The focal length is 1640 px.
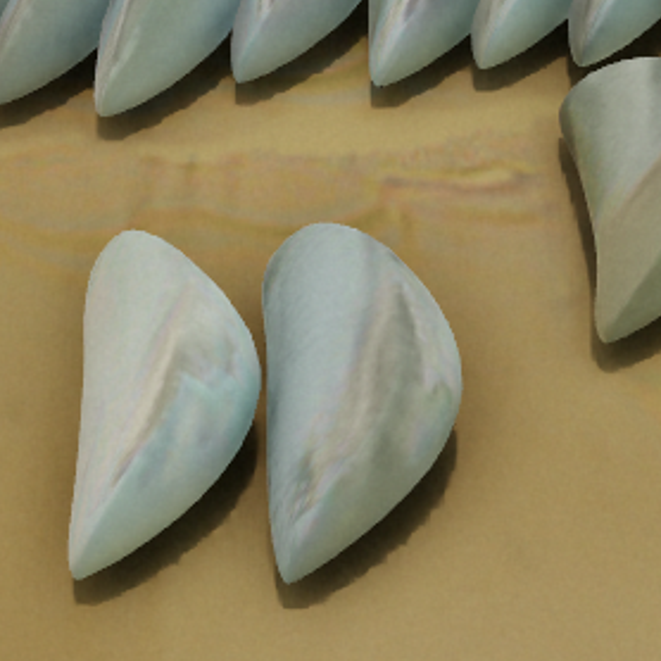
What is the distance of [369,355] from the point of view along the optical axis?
0.181m

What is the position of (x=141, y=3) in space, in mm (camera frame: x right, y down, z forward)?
(-26, -45, 231)

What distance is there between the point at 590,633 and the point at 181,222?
0.083m

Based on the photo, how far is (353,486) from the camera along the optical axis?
0.177 m

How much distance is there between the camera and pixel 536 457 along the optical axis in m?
0.195

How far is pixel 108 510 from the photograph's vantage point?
0.590 ft

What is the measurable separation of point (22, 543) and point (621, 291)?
0.252 ft

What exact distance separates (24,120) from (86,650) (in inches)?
3.51

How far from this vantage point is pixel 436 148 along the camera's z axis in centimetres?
23.1

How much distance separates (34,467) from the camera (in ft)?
0.658

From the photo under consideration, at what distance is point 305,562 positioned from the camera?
0.591 ft

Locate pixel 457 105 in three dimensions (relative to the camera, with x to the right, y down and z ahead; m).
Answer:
(0.018, -0.032, 0.236)

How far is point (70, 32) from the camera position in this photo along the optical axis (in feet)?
0.779

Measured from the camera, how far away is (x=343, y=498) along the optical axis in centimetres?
17.7

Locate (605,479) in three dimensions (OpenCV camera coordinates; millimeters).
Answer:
(32, 18, 192)
